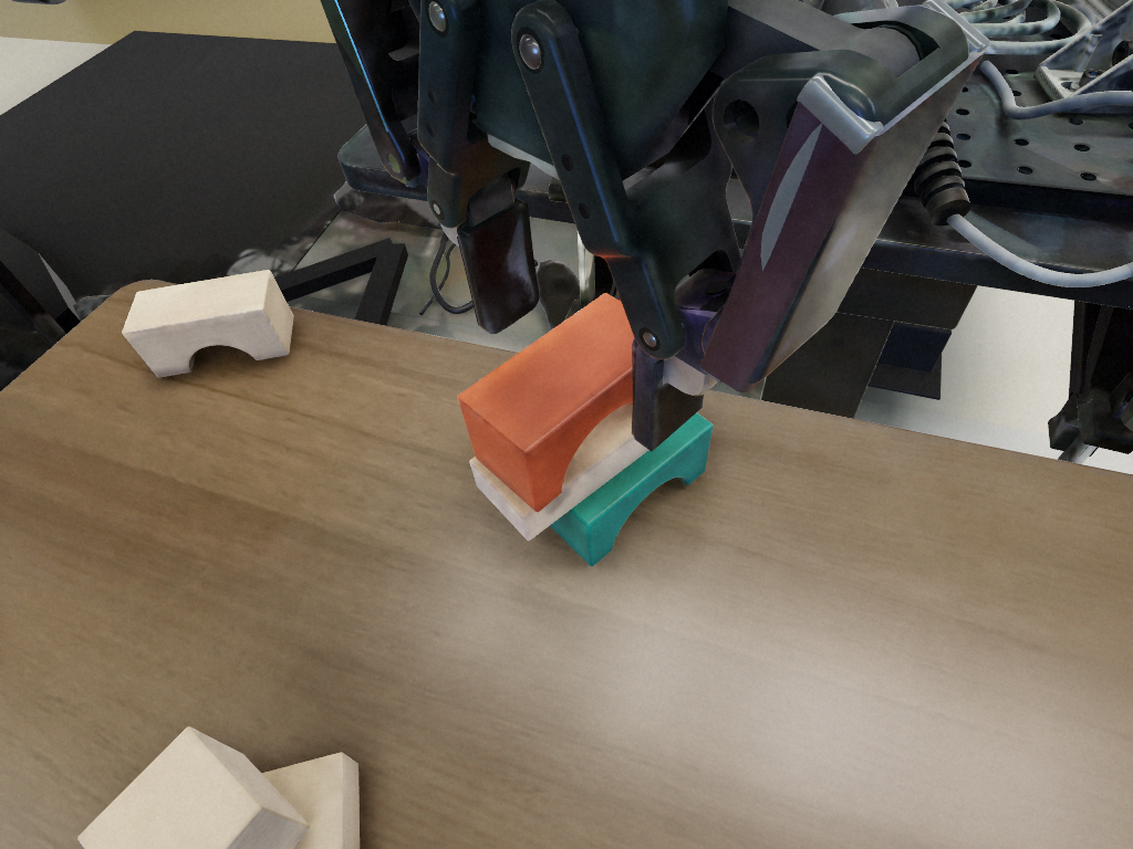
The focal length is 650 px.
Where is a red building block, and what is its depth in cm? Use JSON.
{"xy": [542, 420], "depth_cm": 17.3}
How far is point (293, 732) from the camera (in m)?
0.199
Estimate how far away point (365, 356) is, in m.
0.303
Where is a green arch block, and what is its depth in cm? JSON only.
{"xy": [683, 450], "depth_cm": 22.0}
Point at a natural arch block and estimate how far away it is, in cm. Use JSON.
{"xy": [172, 329], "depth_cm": 28.3}
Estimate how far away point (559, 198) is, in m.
0.298
